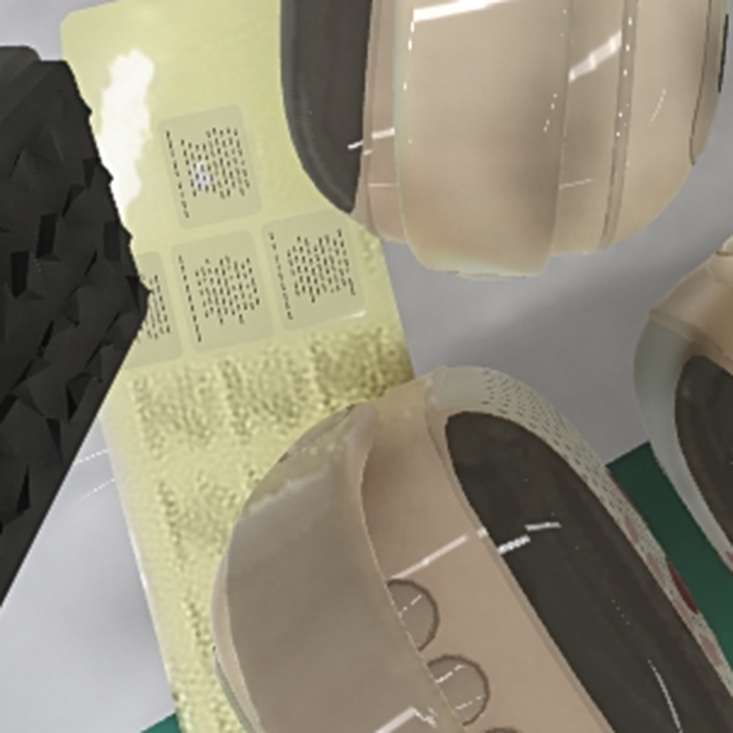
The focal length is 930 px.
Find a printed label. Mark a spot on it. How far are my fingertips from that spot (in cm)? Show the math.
Where the fingertips would meet: pixel (499, 180), depth ≈ 7.2 cm
Printed label: pixel (228, 267), depth ≈ 22.2 cm
Ahead = object depth − fingertip depth = 22.2 − 7.2 = 15.0 cm
Right of the fingertips ≈ -6.5 cm
Down from the fingertips ≈ -0.2 cm
Straight-line distance = √(ahead² + right² + down²) = √(15.0² + (-6.5)² + (-0.2)²) = 16.3 cm
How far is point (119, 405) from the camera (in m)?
0.23
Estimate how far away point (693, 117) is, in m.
0.15
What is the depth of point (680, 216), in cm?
22.4
